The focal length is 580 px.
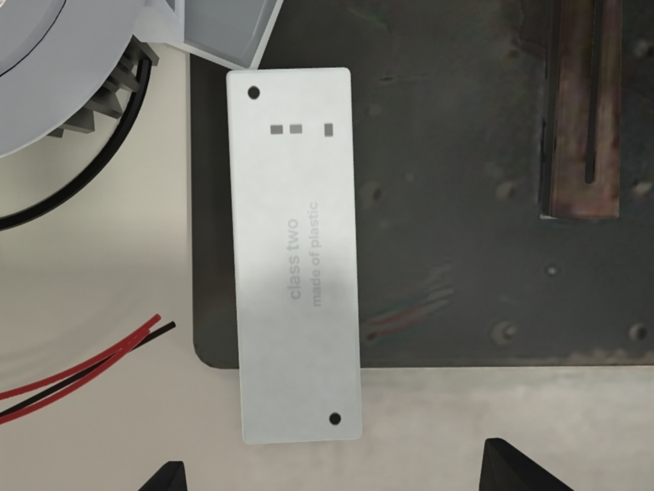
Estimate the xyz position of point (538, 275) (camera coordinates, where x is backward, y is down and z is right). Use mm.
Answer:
(-167, 9, 61)

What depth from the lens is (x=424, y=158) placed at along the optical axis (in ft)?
0.539

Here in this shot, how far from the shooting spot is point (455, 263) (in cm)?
16.6

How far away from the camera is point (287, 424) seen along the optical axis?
0.144 meters

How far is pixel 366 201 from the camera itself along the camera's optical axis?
16.4 cm

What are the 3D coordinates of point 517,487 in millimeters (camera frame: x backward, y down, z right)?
(-89, 37, 29)

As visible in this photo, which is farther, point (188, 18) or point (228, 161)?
point (228, 161)

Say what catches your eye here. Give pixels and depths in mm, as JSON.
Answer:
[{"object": "white driver box", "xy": [294, 398], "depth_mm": 144}]

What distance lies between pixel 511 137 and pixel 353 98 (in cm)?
4.6

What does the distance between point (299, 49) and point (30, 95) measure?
0.259ft

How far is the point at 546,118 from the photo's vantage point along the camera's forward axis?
0.541ft

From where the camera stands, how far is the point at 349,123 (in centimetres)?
14.1

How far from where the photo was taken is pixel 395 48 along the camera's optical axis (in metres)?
0.162

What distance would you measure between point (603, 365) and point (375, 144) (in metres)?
0.092

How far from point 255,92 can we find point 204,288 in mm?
57

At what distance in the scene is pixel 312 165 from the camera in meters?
0.141

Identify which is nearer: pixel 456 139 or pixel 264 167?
pixel 264 167
